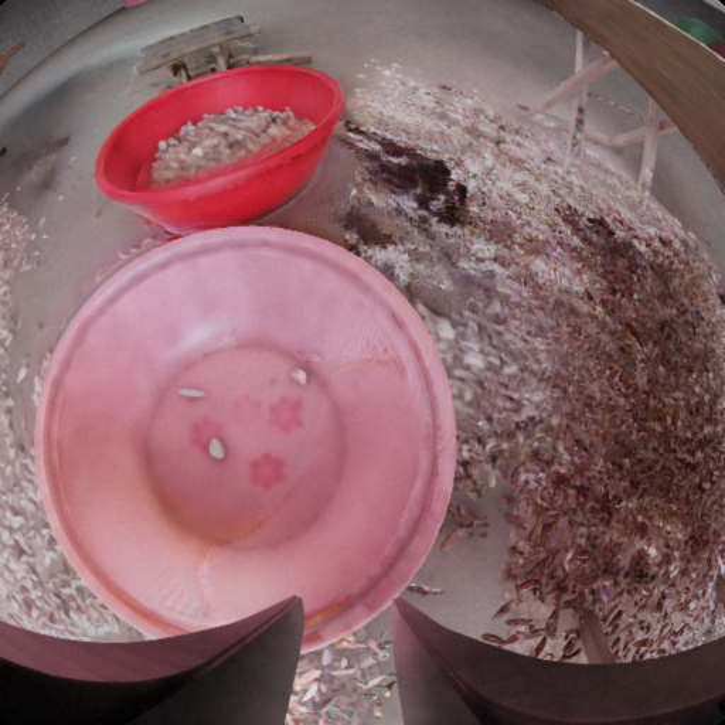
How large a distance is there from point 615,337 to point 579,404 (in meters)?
0.12

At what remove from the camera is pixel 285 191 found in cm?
40.3

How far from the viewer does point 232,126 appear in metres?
0.46

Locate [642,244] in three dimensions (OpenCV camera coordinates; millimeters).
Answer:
(480, -203, 442)

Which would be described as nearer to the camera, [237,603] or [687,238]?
[237,603]

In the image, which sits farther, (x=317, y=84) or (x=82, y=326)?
(x=317, y=84)

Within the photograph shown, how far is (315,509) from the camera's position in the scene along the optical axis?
334 mm

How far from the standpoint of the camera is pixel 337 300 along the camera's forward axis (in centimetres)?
29.7

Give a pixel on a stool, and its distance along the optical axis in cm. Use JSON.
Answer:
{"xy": [187, 41], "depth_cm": 45.2}

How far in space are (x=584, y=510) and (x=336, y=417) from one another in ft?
1.02

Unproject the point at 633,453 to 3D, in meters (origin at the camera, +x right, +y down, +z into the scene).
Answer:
(0.339, 0.114, 0.336)

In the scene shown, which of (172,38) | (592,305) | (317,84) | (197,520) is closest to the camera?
(197,520)

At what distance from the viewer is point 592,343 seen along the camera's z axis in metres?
0.38

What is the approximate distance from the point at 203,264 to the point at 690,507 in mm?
661

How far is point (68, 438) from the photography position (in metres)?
0.24

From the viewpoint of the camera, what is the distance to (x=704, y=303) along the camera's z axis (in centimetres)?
41.4

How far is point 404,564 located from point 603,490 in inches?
11.17

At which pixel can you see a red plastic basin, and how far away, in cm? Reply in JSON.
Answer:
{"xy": [257, 186], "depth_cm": 34.8}

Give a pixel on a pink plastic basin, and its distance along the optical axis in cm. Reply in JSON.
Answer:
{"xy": [213, 317], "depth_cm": 36.1}

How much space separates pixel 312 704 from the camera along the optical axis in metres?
0.25
